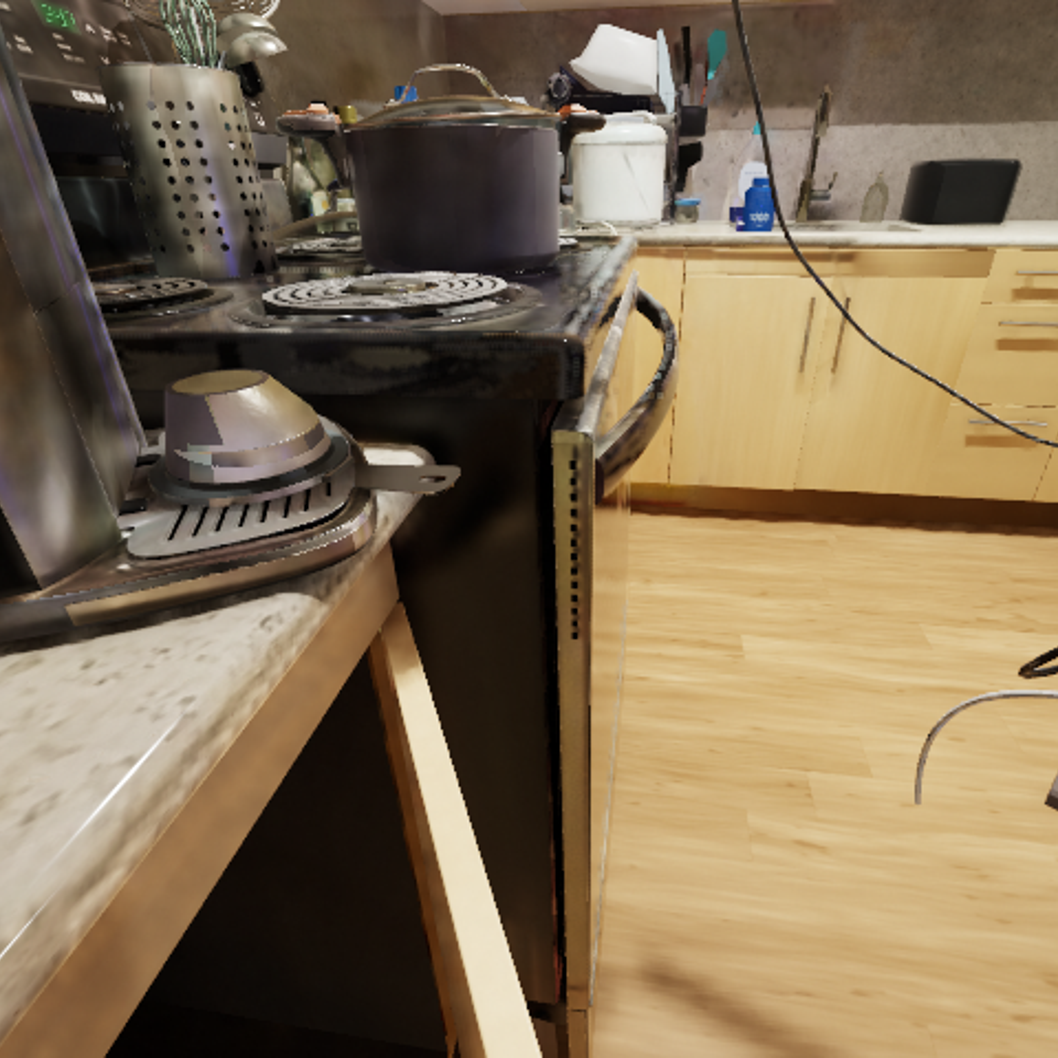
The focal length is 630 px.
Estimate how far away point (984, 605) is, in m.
1.671
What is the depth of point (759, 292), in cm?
170.3
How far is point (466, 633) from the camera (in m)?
0.453
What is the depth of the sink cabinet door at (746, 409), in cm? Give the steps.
Actual size ≈ 61.6 cm
Opposite edges: (740, 487), (757, 275)
Size in pixels = sqrt((757 - 740)^2 + (487 - 275)^2) = 213 px
Distance from the camera = focal length * actual size / size in pixels = 630 * 61.6 / 213 = 182.2 cm
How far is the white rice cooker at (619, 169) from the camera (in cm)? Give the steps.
Actual size ≈ 24.5 cm
Opposite edges: (573, 168), (662, 171)
Size in pixels = sqrt((662 - 573)^2 + (171 - 168)^2) = 89 px
Distance from the camera = focal length * actual size / size in pixels = 630 * 24.5 / 89 = 173.4 cm
